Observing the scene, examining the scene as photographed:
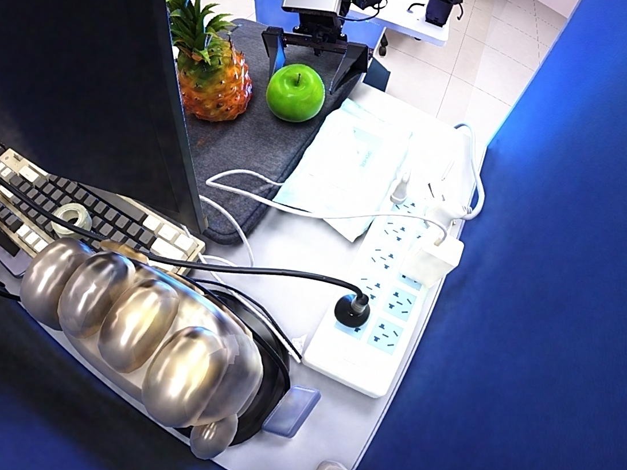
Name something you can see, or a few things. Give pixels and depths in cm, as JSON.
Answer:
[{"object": "white charger cable", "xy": [402, 214], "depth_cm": 31.4}, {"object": "charger plug", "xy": [433, 263], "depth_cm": 37.8}]

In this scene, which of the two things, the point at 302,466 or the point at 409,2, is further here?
the point at 409,2

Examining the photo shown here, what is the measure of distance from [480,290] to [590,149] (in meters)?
0.159

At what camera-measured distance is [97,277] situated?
0.430ft

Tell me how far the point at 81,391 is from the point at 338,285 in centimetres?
24.5

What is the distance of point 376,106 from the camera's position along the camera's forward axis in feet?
1.955

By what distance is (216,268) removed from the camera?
313 mm

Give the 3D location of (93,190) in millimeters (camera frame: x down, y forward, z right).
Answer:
(-55, 410, -273)

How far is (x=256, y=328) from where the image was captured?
38.4cm

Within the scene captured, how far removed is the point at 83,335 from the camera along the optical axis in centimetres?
12.9

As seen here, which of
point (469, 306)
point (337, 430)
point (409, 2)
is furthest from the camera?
point (409, 2)

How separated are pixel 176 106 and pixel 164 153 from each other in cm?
4.1

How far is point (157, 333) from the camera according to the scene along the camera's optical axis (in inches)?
5.19

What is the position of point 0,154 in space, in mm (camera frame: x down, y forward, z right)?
(-118, 413, -462)

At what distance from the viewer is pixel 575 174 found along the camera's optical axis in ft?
0.751

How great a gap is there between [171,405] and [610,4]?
455 millimetres

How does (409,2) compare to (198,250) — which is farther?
(409,2)

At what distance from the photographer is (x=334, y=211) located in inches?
17.38
